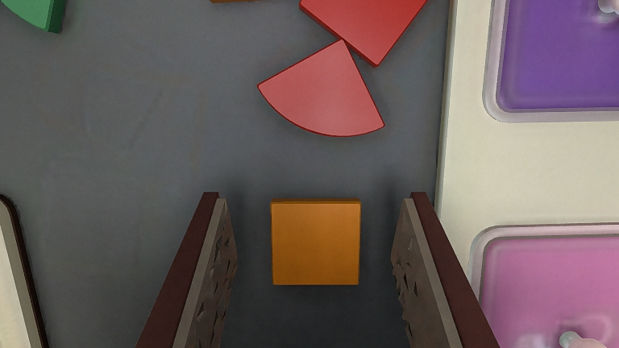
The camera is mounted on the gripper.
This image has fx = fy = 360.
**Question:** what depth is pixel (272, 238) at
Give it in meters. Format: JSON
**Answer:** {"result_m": 0.104}

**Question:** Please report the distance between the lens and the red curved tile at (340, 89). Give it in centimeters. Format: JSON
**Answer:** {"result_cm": 9.5}

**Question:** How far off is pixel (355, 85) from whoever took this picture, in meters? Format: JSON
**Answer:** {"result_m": 0.095}

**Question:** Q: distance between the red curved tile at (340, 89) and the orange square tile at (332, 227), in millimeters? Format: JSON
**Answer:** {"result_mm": 39}

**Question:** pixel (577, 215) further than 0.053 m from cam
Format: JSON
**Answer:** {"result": true}

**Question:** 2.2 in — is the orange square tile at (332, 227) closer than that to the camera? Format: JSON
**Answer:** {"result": false}

